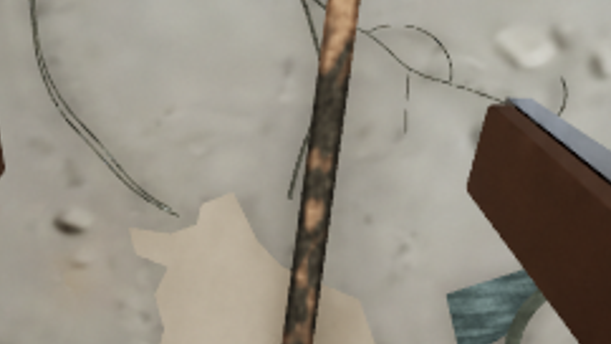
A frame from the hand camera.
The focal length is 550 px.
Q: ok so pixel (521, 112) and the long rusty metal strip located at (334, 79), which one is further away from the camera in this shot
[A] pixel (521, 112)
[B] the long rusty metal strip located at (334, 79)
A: [B]
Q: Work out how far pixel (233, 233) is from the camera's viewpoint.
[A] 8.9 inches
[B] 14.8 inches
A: [A]
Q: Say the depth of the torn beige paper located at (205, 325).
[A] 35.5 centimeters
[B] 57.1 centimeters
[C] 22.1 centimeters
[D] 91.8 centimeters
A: [C]
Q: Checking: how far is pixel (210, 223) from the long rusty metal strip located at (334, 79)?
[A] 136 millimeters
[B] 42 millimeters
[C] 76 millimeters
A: [C]
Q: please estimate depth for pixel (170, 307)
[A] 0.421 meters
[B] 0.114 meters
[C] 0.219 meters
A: [C]
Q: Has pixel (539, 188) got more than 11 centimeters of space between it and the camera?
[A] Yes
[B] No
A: [B]
